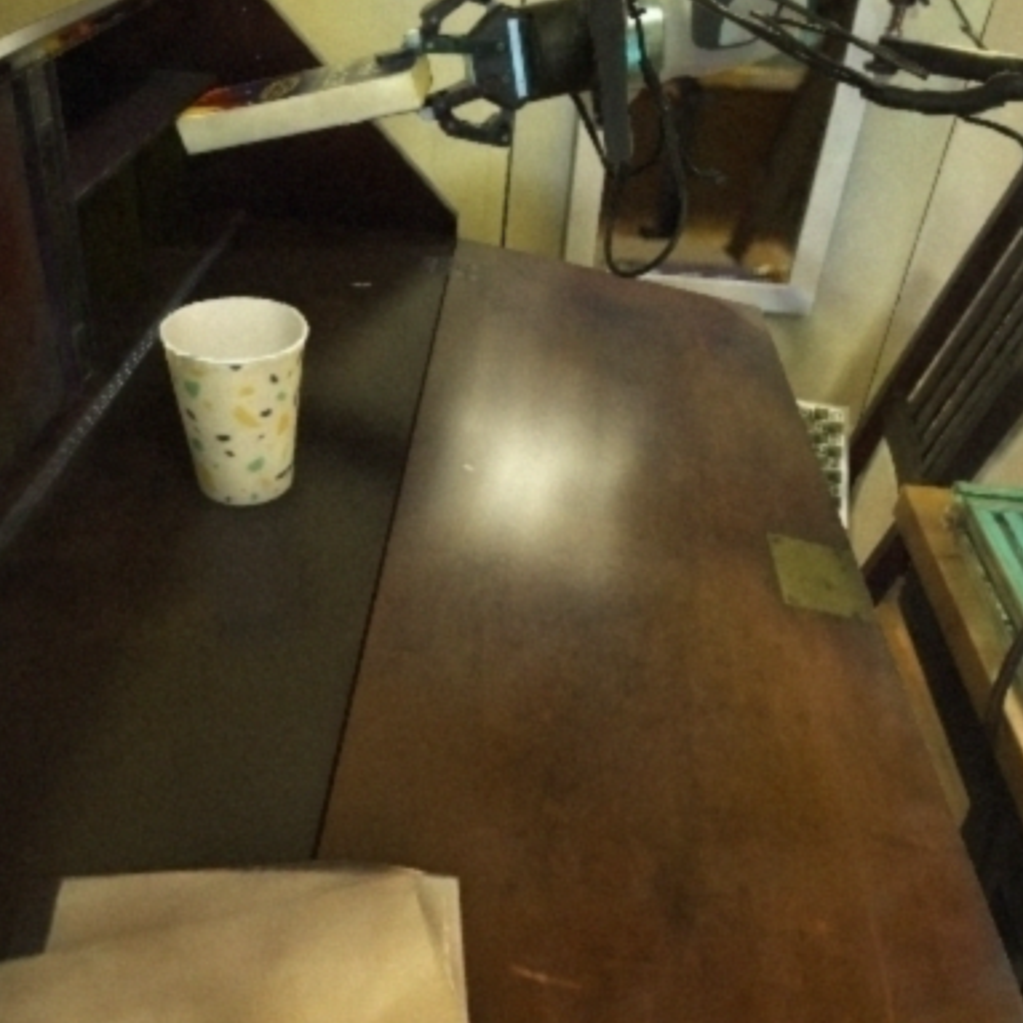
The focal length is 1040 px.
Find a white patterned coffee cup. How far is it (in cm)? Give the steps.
Position in the image: (249, 436)
Opposite edges: (232, 296), (232, 504)
Size in pixels = 504 - 296 = 208 px
Actual size ≈ 13.2 cm
Depth = focal length × actual size / size in pixels = 1040 × 13.2 / 208 = 66.0 cm
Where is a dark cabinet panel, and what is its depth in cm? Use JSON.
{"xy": [6, 327], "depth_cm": 64.7}
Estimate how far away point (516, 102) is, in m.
0.872
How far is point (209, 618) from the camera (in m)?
0.580
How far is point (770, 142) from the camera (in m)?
1.442
